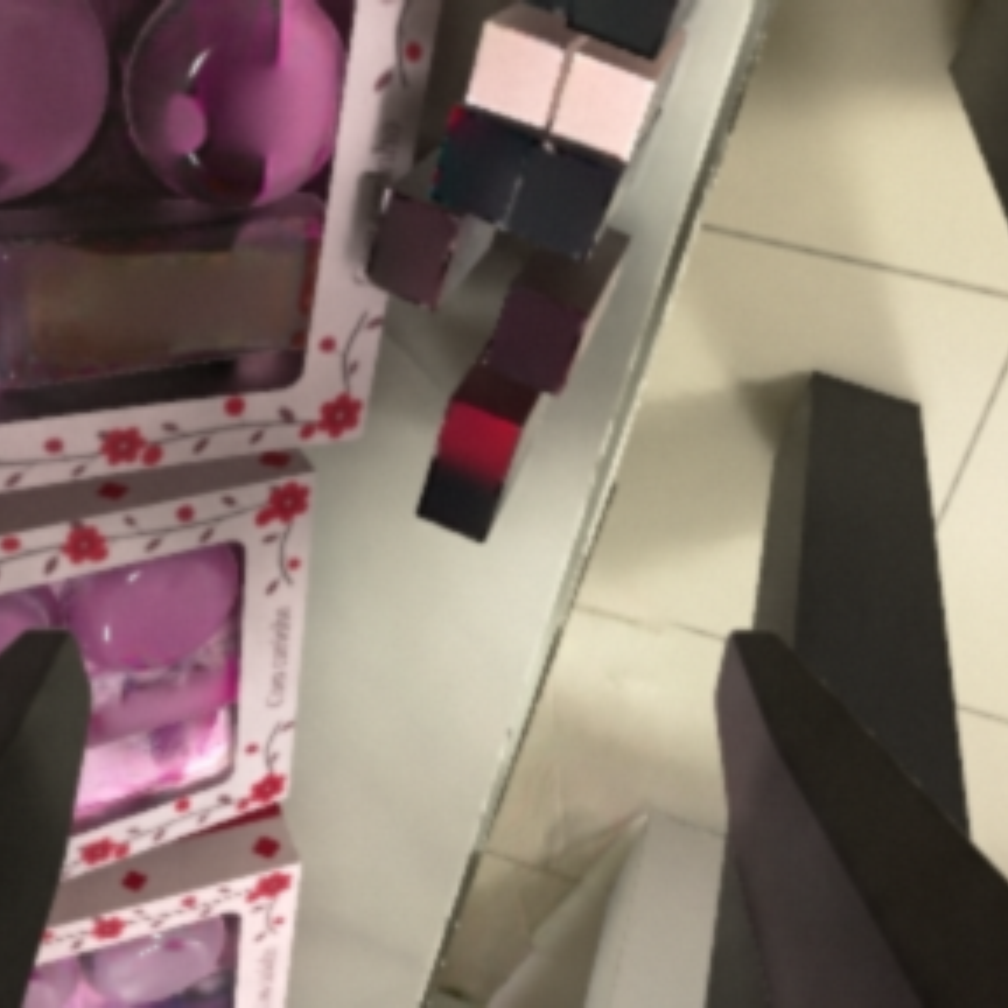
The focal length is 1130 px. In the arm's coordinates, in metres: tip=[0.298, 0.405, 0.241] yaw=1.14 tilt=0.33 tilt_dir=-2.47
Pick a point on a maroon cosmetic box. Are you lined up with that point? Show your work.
Maroon cosmetic box: pixel (558, 334)
Spot straight below the gripper: (706, 99)
Gap right in the picture ≈ -0.027 m
Gap up in the picture ≈ -0.047 m
Picture right, in the arm's axes = (cos(yaw), sin(yaw)) = (cos(1.14), sin(1.14)) = (0.418, 0.909)
Picture up, in the arm's axes = (-sin(yaw), cos(yaw)) = (-0.909, 0.418)
Move = gap right × picture right + gap up × picture up = -0.027 × (0.418, 0.909) + (-0.047) × (-0.909, 0.418) = (0.031, -0.044) m
New position = tip + move = (0.298, 0.405) + (0.031, -0.044) = (0.329, 0.361) m
Distance to move = √(0.031² + (-0.044)²) = 0.054 m
Lined up (within 0.02 m)? 0.054 ≥ 0.02, so no
